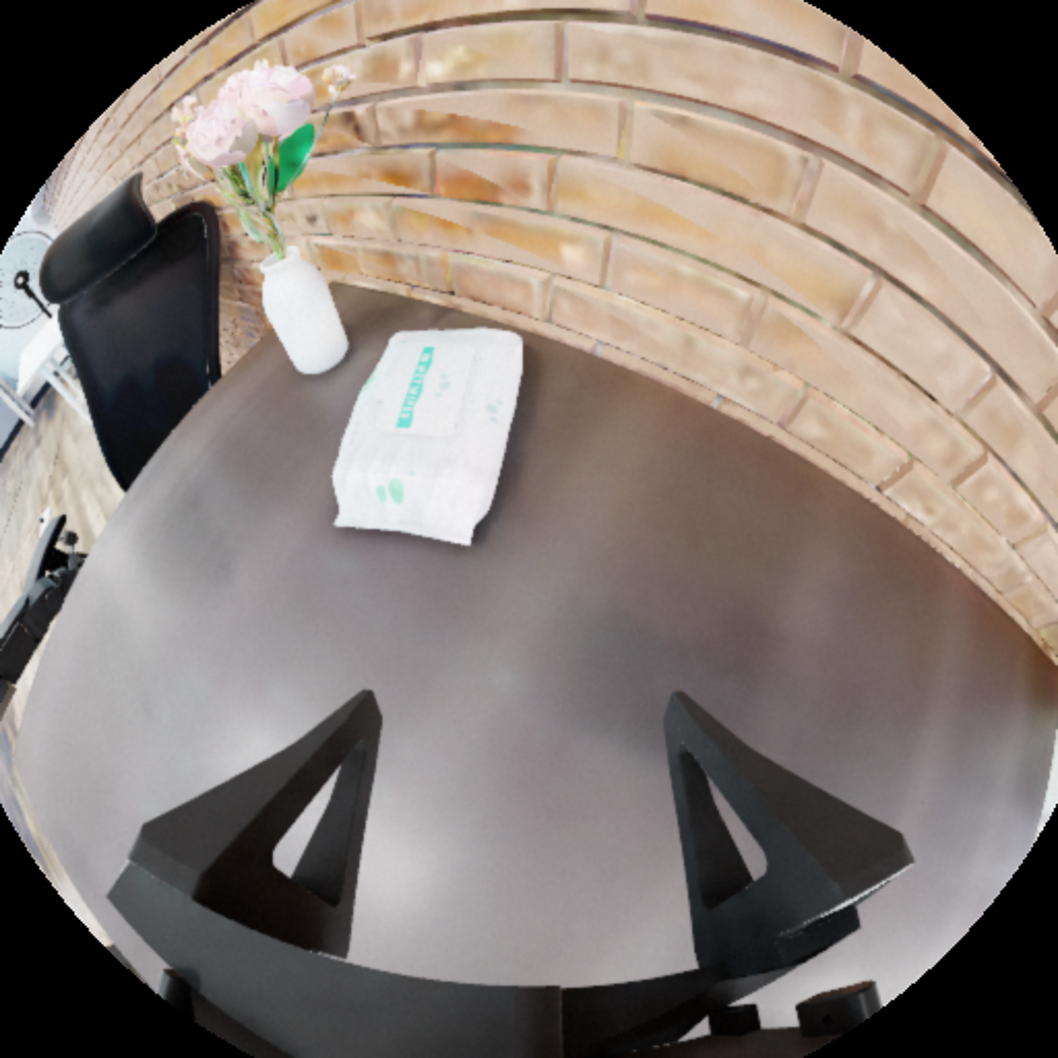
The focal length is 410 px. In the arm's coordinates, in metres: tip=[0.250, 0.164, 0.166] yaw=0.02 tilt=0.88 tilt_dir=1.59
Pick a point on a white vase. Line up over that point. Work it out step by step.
White vase: at (300, 292)
Where the gripper would land: (525, 710)
Error right in the picture ≈ -0.196 m
Error up in the picture ≈ 0.304 m
Picture right, in the arm's axes = (cos(yaw), sin(yaw)) = (cos(0.02), sin(0.02)) = (1.000, 0.020)
Picture up, in the arm's axes = (-sin(yaw), cos(yaw)) = (-0.020, 1.000)
Move = error right × picture right + error up × picture up = -0.196 × (1.000, 0.020) + 0.304 × (-0.020, 1.000) = (-0.202, 0.300) m
Goal = tip + move = (0.250, 0.164) + (-0.202, 0.300) = (0.048, 0.464) m
Distance to move = √((-0.202)² + 0.300²) = 0.362 m
Lined up before moving (within 0.02 m)? 0.362 ≥ 0.02, so no
